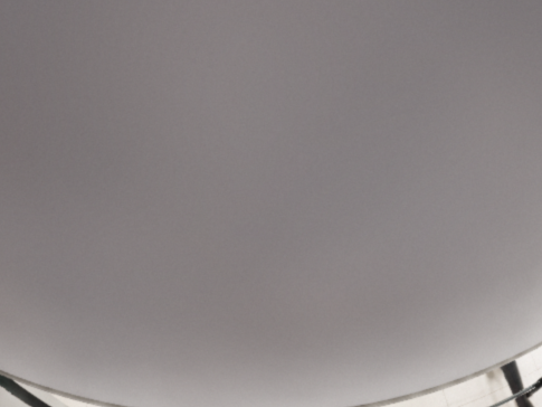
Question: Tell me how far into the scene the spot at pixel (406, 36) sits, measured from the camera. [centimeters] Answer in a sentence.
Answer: It's roughly 11.7 cm from the lens.

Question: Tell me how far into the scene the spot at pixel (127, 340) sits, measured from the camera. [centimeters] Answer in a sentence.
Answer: It's roughly 24.4 cm from the lens.

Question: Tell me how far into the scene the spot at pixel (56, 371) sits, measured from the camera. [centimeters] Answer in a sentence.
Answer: It's roughly 31.7 cm from the lens.

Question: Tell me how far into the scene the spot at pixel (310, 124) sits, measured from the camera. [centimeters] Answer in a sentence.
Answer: It's roughly 14.1 cm from the lens.

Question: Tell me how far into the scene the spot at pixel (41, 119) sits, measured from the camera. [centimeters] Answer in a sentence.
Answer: It's roughly 13.0 cm from the lens.

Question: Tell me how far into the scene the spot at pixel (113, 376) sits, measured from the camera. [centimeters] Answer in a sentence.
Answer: It's roughly 29.8 cm from the lens.

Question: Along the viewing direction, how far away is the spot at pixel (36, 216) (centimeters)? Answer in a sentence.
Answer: It's roughly 16.6 cm from the lens.

